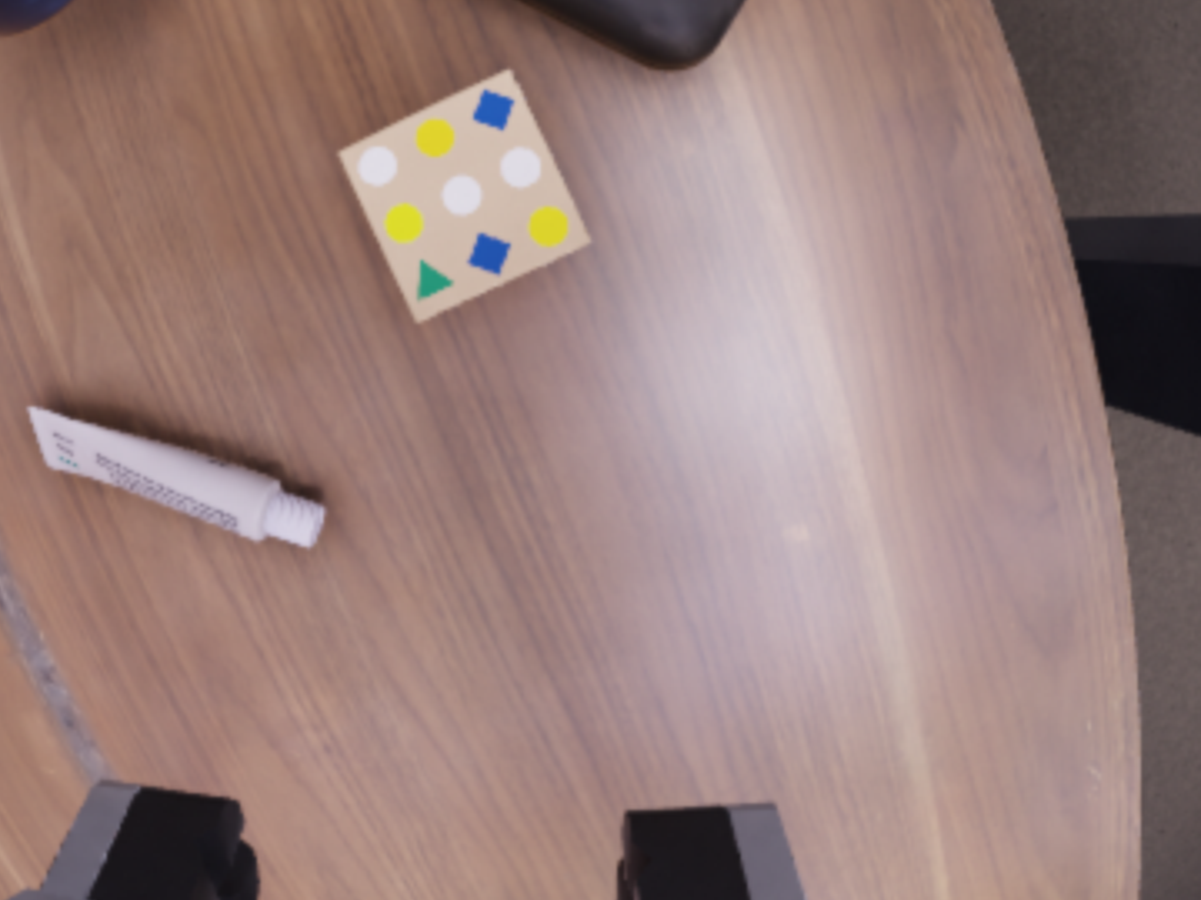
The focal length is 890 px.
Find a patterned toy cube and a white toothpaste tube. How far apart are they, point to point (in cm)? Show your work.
Patterned toy cube: at (498, 198), depth ≈ 25.0 cm
White toothpaste tube: at (78, 448), depth ≈ 30.9 cm
Offset across the image ≈ 18.2 cm
Depth offset = 30.9 - 25.0 = 5.9 cm
Distance = √(offset across the image² + depth offset²) = √(18.2² + 5.9²) = 19.1 cm
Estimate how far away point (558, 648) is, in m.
0.33
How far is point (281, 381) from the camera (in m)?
0.32
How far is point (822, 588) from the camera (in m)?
0.32
